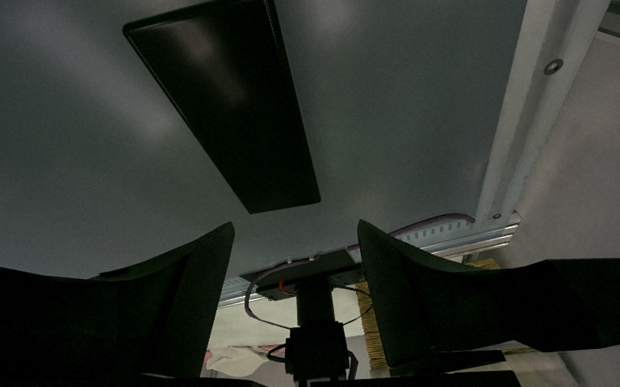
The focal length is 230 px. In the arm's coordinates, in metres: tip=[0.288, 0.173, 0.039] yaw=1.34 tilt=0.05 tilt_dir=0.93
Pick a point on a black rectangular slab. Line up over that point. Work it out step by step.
Black rectangular slab: at (203, 76)
Spot straight below the gripper: (292, 166)
Error right in the picture: about -0.046 m
Error up in the picture: about 0.066 m
Picture right, in the arm's axes = (cos(yaw), sin(yaw)) = (cos(1.34), sin(1.34)) = (0.229, 0.973)
Picture up, in the arm's axes = (-sin(yaw), cos(yaw)) = (-0.973, 0.229)
Move = error right * picture right + error up * picture up = -0.046 * (0.229, 0.973) + 0.066 * (-0.973, 0.229) = (-0.075, -0.030) m
New position = tip + move = (0.288, 0.173) + (-0.075, -0.030) = (0.213, 0.143) m
Distance to move = sqrt((-0.075)^2 + (-0.030)^2) = 0.081 m
Already lined up (within 0.02 m)? 0.081 >= 0.02, so no
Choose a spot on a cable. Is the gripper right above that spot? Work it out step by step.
Cable: at (450, 217)
Spot straight below the gripper: (292, 166)
Error right in the picture: about 0.178 m
Error up in the picture: about -0.091 m
Picture right, in the arm's axes = (cos(yaw), sin(yaw)) = (cos(1.34), sin(1.34)) = (0.229, 0.973)
Picture up, in the arm's axes = (-sin(yaw), cos(yaw)) = (-0.973, 0.229)
Move = error right * picture right + error up * picture up = 0.178 * (0.229, 0.973) + (-0.091) * (-0.973, 0.229) = (0.129, 0.152) m
New position = tip + move = (0.288, 0.173) + (0.129, 0.152) = (0.417, 0.325) m
Distance to move = sqrt(0.129^2 + 0.152^2) = 0.199 m
Lined up (within 0.02 m)? 0.199 >= 0.02, so no
